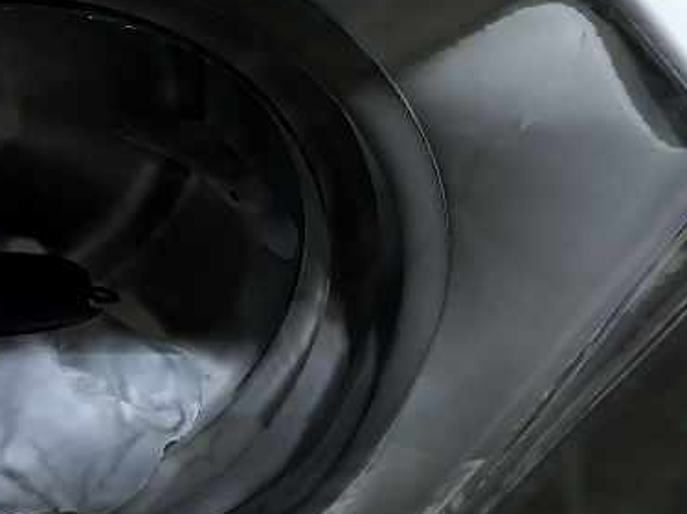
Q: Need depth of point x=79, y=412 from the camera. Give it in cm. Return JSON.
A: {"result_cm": 49.6}
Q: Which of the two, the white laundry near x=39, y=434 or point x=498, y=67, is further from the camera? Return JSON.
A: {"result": "white laundry near x=39, y=434"}
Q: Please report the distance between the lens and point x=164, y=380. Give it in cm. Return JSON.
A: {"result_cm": 55.9}
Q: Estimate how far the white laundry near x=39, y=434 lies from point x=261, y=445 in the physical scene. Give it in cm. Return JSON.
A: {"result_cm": 16.4}
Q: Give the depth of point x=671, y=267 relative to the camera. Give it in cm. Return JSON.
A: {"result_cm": 35.8}
